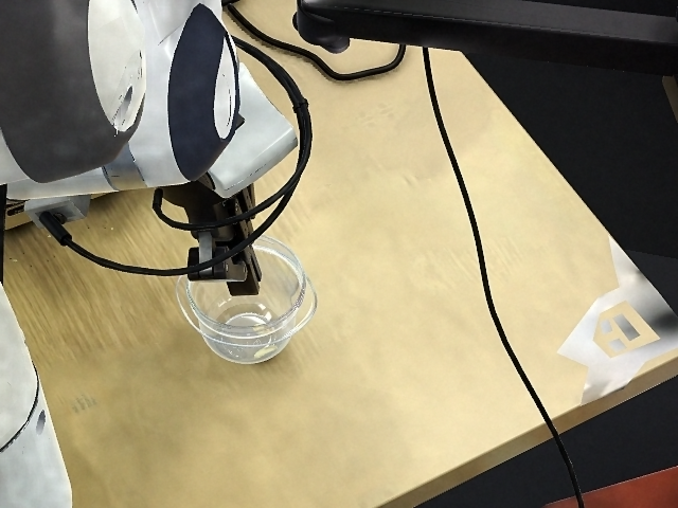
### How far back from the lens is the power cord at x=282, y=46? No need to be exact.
Approximately 181 cm.

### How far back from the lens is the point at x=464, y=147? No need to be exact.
Approximately 175 cm.

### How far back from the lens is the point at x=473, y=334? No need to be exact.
Approximately 164 cm.

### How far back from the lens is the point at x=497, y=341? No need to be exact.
Approximately 164 cm.

